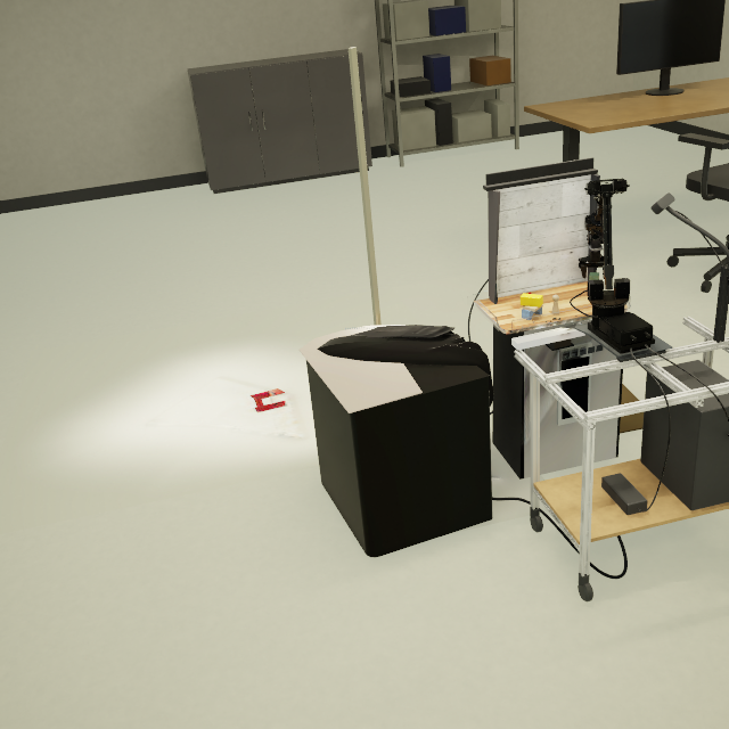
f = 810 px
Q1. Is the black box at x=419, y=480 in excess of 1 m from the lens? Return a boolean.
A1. true

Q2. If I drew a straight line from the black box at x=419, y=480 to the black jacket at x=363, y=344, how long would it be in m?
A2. 0.43

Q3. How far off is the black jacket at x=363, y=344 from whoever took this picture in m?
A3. 2.41

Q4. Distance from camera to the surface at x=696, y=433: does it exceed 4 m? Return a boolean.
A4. false

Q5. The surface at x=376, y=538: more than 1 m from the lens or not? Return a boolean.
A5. true

